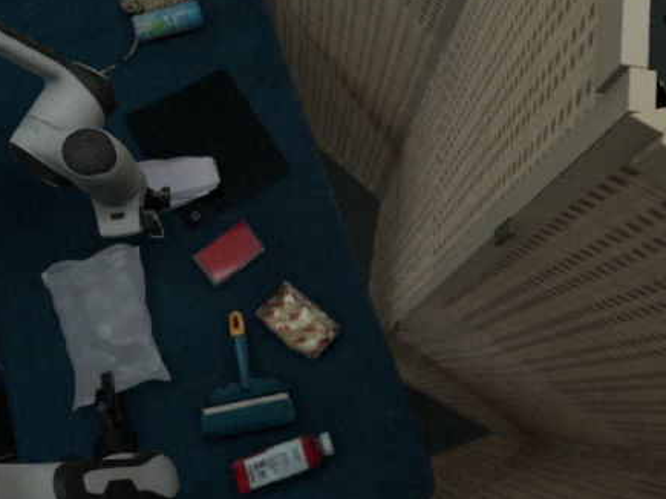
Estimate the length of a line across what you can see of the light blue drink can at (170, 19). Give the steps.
Real span ≈ 14.4 cm
Edges: (134, 29), (200, 11)
Apparent span = √((200 − 134)² + (29 − 11)²) = 68 px
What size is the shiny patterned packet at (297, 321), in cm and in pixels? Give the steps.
Real span ≈ 14.9 cm
Edges: (269, 297), (325, 346)
Apparent span = √((325 − 269)² + (346 − 297)²) = 74 px
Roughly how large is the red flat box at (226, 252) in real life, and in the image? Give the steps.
Real span ≈ 11.4 cm
Edges: (206, 268), (252, 234)
Apparent span = √((252 − 206)² + (268 − 234)²) = 57 px
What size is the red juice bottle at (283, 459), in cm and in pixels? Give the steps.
Real span ≈ 16.4 cm
Edges: (235, 478), (322, 445)
Apparent span = √((322 − 235)² + (478 − 445)²) = 93 px
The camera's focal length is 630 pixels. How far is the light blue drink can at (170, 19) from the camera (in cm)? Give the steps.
Depth = focal length × real span / apparent span = 630 × 14.4 / 68 = 133.4 cm
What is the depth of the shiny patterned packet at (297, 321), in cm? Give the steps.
Depth = focal length × real span / apparent span = 630 × 14.9 / 74 = 126.9 cm
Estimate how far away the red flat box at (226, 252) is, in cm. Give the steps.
Depth = focal length × real span / apparent span = 630 × 11.4 / 57 = 126.0 cm
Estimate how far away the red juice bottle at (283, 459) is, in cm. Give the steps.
Depth = focal length × real span / apparent span = 630 × 16.4 / 93 = 111.1 cm
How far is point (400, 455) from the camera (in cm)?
121.7
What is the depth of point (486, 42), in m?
0.788
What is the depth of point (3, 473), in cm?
70.8
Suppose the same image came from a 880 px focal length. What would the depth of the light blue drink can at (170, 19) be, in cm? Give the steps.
Depth = focal length × real span / apparent span = 880 × 14.4 / 68 = 186.4 cm
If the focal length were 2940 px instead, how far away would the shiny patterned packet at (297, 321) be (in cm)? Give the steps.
Depth = focal length × real span / apparent span = 2940 × 14.9 / 74 = 592.0 cm
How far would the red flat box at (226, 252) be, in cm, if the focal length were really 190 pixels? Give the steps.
Depth = focal length × real span / apparent span = 190 × 11.4 / 57 = 38.0 cm
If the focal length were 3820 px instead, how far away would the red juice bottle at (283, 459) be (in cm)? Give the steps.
Depth = focal length × real span / apparent span = 3820 × 16.4 / 93 = 673.6 cm
